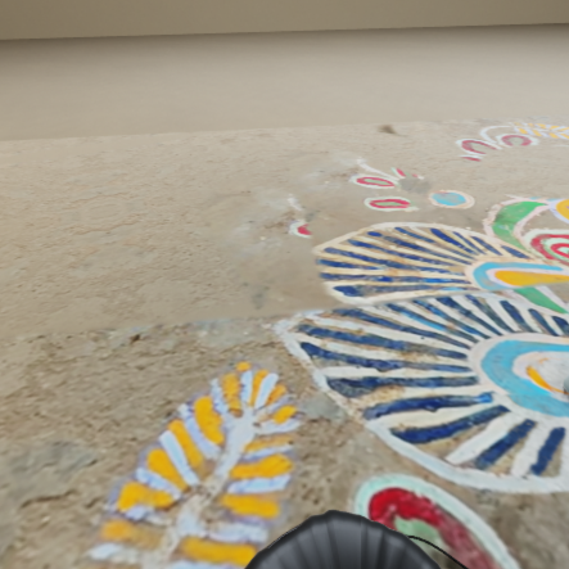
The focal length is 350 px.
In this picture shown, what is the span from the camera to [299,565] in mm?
90

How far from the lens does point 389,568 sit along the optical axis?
90 mm

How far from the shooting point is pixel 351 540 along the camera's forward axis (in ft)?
0.31

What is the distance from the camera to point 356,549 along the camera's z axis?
0.306ft

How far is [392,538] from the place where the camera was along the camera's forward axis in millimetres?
97
